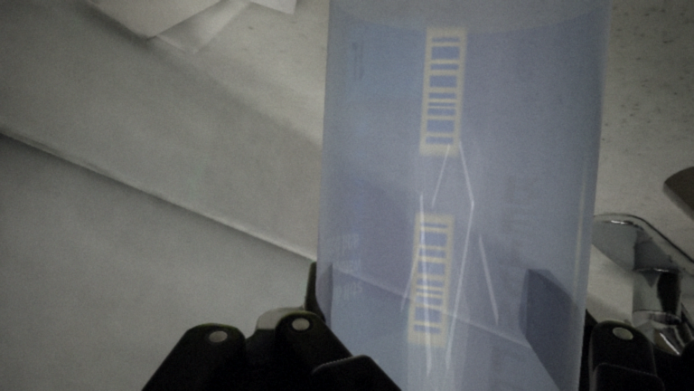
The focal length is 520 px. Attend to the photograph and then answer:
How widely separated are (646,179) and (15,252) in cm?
44.6

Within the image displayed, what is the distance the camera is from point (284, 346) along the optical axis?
113 mm

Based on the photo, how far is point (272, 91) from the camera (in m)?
0.402

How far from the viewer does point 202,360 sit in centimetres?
10.5

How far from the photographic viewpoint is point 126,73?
1.184 ft

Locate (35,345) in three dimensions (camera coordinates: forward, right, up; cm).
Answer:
(31.5, -19.0, -9.1)

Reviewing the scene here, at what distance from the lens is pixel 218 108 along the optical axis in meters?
0.402

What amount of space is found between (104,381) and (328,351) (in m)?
0.287

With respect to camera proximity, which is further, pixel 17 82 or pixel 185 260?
pixel 185 260

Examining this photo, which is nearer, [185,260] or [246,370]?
[246,370]

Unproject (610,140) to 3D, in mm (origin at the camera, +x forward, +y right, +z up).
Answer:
(363, 185, 38)

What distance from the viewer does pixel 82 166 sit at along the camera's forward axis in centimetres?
34.5

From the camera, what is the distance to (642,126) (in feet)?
1.114

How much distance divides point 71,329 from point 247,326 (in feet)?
0.408

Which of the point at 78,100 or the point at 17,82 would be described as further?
the point at 78,100

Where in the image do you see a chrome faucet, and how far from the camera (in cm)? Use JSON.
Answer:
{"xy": [655, 298], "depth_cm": 51.1}

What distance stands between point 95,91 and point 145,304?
0.148 meters

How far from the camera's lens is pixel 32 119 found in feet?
1.051
